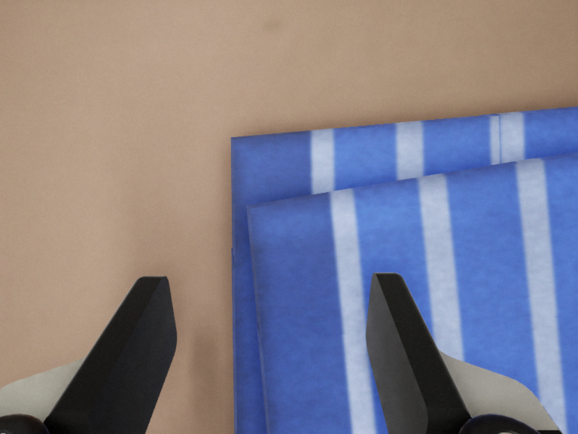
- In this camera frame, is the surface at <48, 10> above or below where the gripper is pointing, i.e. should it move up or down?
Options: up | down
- up
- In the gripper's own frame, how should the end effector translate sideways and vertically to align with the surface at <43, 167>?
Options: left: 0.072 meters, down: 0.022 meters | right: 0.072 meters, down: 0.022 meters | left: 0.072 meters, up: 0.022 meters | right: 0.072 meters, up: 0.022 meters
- left: 0.072 meters, up: 0.022 meters
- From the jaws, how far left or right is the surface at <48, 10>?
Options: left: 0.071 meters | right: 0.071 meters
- left: 0.071 meters
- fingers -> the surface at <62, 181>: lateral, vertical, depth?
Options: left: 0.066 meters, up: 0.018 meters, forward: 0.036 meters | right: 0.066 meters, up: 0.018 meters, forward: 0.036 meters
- left: 0.066 meters, up: 0.018 meters, forward: 0.036 meters
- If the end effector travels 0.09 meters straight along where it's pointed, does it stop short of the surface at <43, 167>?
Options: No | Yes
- No
